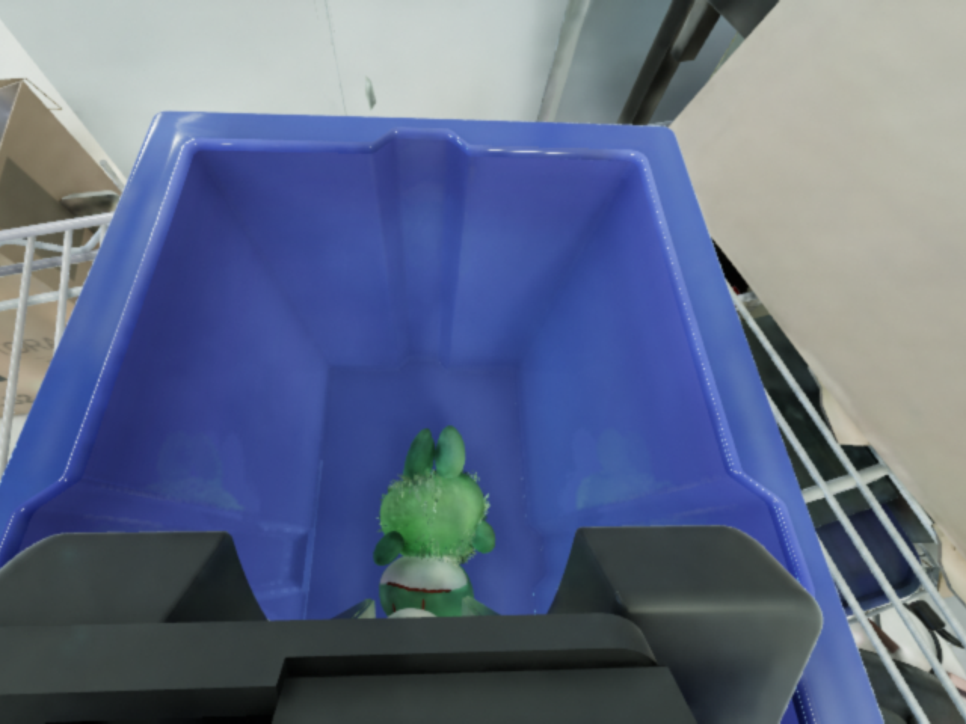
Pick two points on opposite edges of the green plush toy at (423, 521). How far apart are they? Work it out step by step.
True size: about 4.2 cm
Edge pixels: (380, 521), (485, 521)
Size in the image = 485 - 380 = 105 px
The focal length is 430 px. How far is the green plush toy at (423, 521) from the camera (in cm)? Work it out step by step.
Depth = focal length * true size / size in the image = 430 * 4.2 / 105 = 17.2 cm
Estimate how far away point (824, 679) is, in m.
0.064
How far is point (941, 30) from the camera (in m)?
0.194
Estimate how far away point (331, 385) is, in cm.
21.2
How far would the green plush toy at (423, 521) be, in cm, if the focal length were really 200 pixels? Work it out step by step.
Depth = focal length * true size / size in the image = 200 * 4.2 / 105 = 8.0 cm
